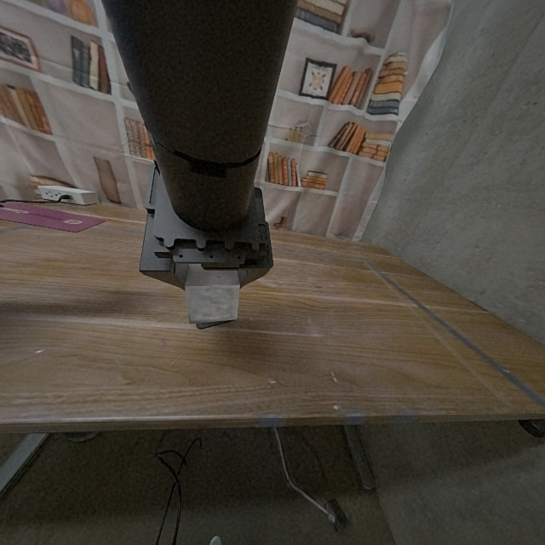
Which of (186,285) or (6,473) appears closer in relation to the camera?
(186,285)

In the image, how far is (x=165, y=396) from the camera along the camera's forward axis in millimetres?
174

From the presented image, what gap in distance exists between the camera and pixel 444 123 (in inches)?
25.04

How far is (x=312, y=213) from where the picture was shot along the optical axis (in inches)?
31.93

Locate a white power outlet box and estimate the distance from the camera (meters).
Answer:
(53,195), 0.616 meters

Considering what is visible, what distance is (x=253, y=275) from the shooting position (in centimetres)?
16.0

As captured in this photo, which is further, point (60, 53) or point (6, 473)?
point (6, 473)

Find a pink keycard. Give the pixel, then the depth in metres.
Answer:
[79, 222], 0.195 metres

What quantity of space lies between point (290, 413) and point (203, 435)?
91.9 centimetres

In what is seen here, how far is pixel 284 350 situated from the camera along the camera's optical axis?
245 millimetres

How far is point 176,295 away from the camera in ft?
1.007

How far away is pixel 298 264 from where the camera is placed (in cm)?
51.2

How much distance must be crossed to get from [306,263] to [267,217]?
37.7 cm

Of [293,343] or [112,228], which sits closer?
[293,343]

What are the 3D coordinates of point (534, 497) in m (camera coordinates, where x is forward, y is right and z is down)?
(0.354, 0.563, 0.484)

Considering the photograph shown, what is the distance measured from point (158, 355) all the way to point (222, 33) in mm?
270

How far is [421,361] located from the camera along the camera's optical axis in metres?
0.270

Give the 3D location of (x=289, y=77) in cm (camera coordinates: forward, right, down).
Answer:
(58.1, 5.9, -68.8)

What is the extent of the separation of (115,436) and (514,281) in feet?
4.967
